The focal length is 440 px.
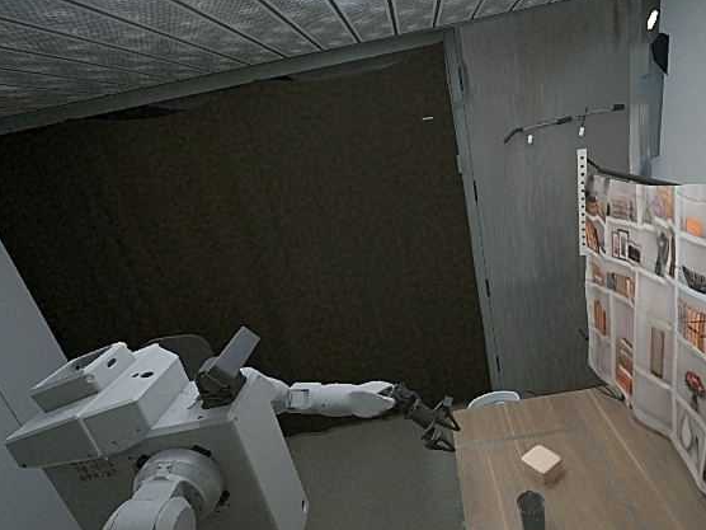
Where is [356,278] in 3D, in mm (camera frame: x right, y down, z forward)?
(55, 107, 2849)

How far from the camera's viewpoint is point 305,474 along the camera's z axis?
9.366ft

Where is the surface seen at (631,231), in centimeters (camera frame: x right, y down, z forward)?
(90.7, -10.4, 129.0)

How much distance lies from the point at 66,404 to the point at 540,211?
2528 millimetres

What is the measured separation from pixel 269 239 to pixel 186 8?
1.47 metres

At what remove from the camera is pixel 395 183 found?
104.01 inches

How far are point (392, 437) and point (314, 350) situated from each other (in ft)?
2.69

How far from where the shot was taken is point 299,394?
151.6cm

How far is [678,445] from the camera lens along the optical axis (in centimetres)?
115.4

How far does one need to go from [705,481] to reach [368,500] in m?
1.89

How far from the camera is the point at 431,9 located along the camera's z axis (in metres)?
1.99

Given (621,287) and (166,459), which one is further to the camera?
(621,287)

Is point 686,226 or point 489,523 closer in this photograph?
point 686,226

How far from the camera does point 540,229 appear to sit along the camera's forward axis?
2675mm

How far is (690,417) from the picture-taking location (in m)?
1.07

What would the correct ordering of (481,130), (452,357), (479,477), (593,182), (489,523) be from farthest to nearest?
(452,357) → (481,130) → (593,182) → (479,477) → (489,523)

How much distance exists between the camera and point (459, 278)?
278.2 cm
